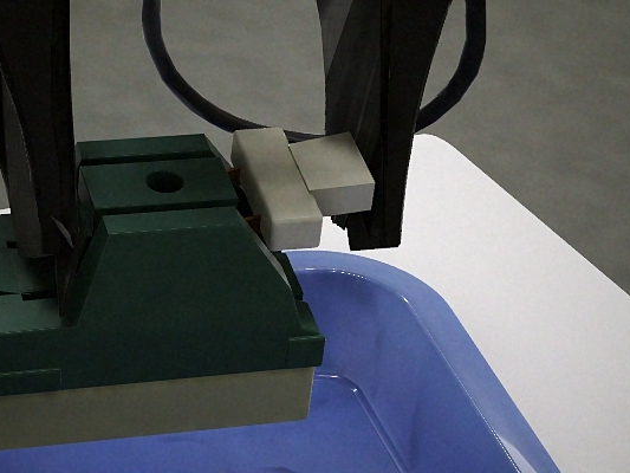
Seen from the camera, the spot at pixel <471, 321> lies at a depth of 76.3 cm.
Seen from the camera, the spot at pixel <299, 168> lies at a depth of 49.1 cm.
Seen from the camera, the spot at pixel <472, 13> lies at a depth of 60.6 cm.
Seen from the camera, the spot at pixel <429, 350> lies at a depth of 68.8 cm.
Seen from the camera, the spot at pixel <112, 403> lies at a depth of 48.8 cm.
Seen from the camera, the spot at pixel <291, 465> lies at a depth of 67.9 cm.
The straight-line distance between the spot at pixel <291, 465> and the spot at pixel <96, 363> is 20.5 cm.
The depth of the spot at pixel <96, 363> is 48.1 cm.
